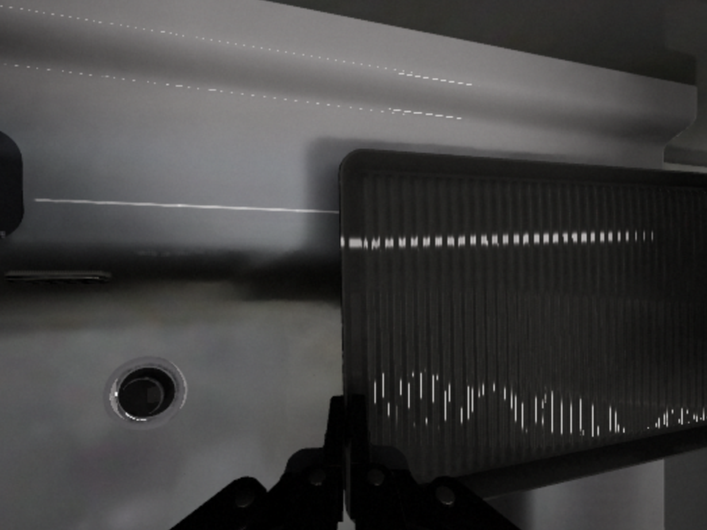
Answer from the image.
Seen from the camera, point (694, 231) lies at a depth of 16.7 cm.
Of point (640, 275) and point (457, 345), the more remote from the camera is point (640, 275).
Measured from the camera, point (372, 150) is 11.6 cm away.
From where the picture was taken, point (429, 241) is about 13.0 cm away.
From the lens, point (553, 386) is about 14.6 cm away.
Point (677, 280) and point (372, 150) sit about 20.9 cm from each other.
Point (677, 280) is at a depth of 16.5 cm.
